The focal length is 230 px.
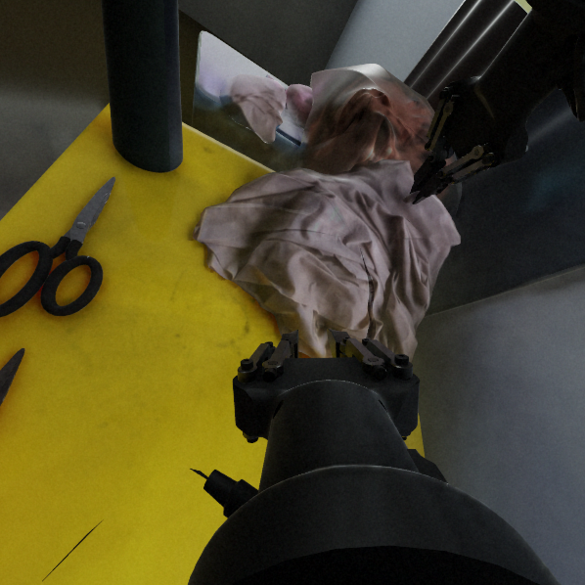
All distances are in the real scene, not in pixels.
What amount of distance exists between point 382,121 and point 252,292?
0.33m

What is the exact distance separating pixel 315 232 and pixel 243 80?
33.4 cm

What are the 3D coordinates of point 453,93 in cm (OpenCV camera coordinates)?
(14.8, -18.3, 21.5)

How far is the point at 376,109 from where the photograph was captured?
0.37m

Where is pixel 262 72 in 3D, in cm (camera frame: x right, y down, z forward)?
(-6.3, -46.6, 49.8)

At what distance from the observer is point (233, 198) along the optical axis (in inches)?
11.80

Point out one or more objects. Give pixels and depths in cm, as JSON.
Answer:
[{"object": "dark thread cone", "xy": [139, 121], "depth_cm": 23.2}, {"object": "black handled scissors", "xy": [88, 218], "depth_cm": 22.3}, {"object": "small pink fabric scrap", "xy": [252, 106], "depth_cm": 38.7}]

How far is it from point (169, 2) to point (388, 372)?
30.1 cm

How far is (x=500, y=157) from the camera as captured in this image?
0.644ft

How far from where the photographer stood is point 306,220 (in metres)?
0.28

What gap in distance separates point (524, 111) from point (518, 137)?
0.72 inches

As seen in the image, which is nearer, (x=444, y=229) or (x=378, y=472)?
(x=378, y=472)

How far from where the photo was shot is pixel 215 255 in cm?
27.0

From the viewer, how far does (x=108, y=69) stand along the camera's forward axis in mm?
209

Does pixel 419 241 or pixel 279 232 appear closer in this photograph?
pixel 279 232

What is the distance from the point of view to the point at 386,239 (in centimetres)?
32.1

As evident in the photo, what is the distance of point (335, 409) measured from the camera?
70 millimetres

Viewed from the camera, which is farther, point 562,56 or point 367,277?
point 367,277
